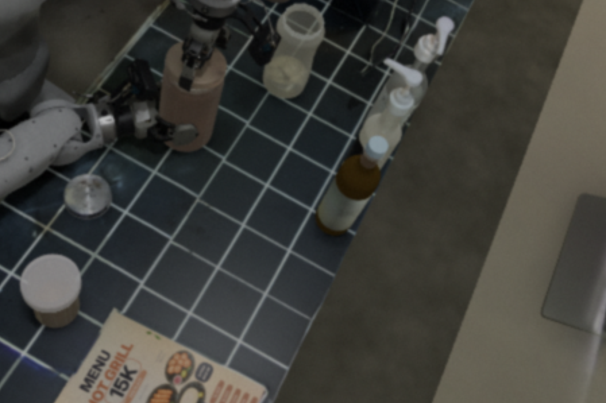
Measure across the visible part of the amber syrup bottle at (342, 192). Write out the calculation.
Physical size ≈ 6.9 cm
Opposite edges: (330, 185), (364, 205)
Apparent size = sqrt((364 - 330)^2 + (205 - 185)^2) = 39 px
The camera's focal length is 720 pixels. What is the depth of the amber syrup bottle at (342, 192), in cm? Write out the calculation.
Distance = focal length * physical size / apparent size = 720 * 6.9 / 39 = 127.4 cm
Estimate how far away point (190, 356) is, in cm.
121.7
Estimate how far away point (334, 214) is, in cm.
131.1
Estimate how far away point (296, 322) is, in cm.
128.5
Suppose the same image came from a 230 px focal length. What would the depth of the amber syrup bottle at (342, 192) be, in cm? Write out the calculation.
Distance = focal length * physical size / apparent size = 230 * 6.9 / 39 = 40.7 cm
